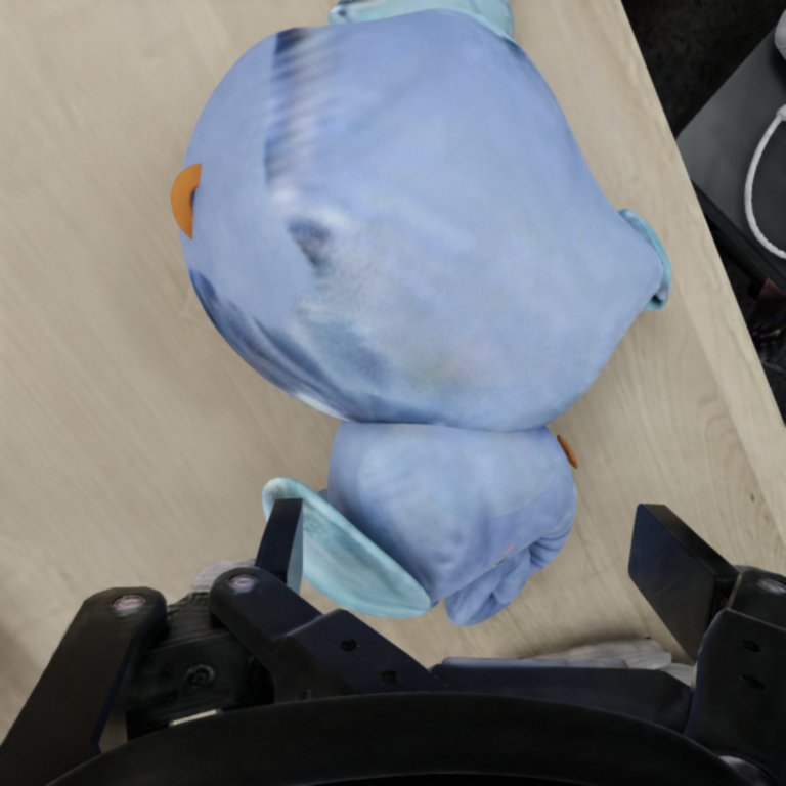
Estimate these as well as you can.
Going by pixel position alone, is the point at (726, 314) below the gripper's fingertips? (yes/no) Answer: No
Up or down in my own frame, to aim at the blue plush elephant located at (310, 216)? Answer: up
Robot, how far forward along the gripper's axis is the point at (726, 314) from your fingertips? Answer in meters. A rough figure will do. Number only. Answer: 0.13
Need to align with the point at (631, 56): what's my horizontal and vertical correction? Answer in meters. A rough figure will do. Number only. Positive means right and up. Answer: [+0.09, +0.15]
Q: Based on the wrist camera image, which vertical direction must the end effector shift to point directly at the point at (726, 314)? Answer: up
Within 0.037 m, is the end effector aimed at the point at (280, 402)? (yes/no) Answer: No
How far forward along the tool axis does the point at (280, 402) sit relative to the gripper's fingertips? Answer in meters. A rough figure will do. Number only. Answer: 0.13
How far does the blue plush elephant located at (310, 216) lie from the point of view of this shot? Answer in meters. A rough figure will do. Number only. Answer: 0.15
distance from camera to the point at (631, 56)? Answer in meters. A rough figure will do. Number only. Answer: 0.26
